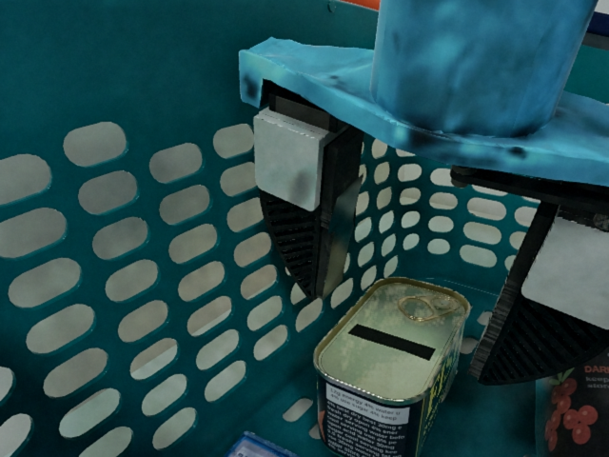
**Tell me how far into the scene point column 414, row 27 sits, measured from the camera. Measure in millimeters. Use a full sentence.**
Relative to the camera, point column 414, row 27 sits at a depth of 121 millimetres.

**What's farther from the viewpoint: point column 96, row 117 or the rectangular tin can at pixel column 410, row 339? Use a full sentence.**
In this photo, of point column 96, row 117 and the rectangular tin can at pixel column 410, row 339, the more distant one is the rectangular tin can at pixel column 410, row 339.

**Which one's nearer, point column 167, row 215 or point column 563, row 238? Use a full sentence.**
Of point column 167, row 215 and point column 563, row 238, the shallower in depth is point column 563, row 238.

**Is point column 171, row 433 at a shallower depth than point column 573, row 69? (yes/no)**
Yes

**Point column 573, row 69 is how far from point column 171, row 433? Measure in millimeters. Use a full sentence.**
The vector from point column 171, row 433 to point column 573, row 69 has a length of 317 millimetres.

**Based on this photo, what's the distance between point column 167, row 215 and the rectangular tin can at pixel column 410, row 339? Measure in millimeters. Use a full sentence.**
A straight line from point column 167, row 215 to the rectangular tin can at pixel column 410, row 339 would be 158 millimetres long.

